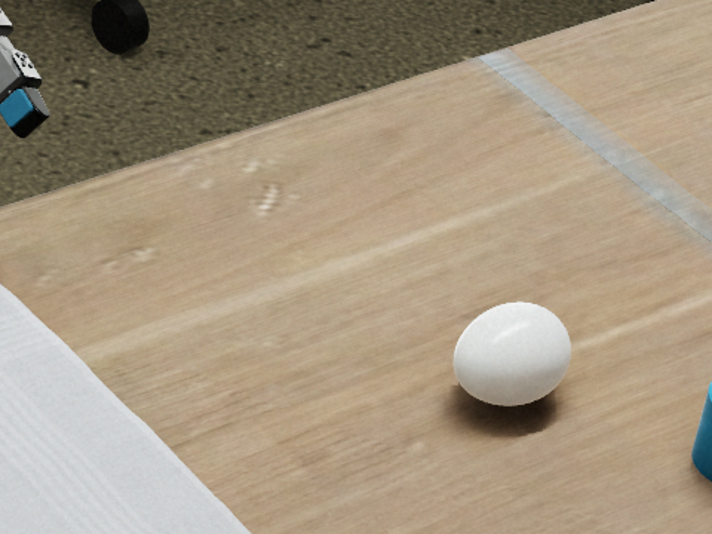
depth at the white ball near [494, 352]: 1.7 m.
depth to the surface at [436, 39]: 3.7 m.
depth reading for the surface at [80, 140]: 3.5 m.
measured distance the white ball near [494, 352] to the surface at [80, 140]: 1.8 m.
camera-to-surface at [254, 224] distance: 1.8 m.
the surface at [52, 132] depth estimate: 3.5 m.
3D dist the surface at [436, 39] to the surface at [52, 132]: 0.5 m.
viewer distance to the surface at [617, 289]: 1.8 m.
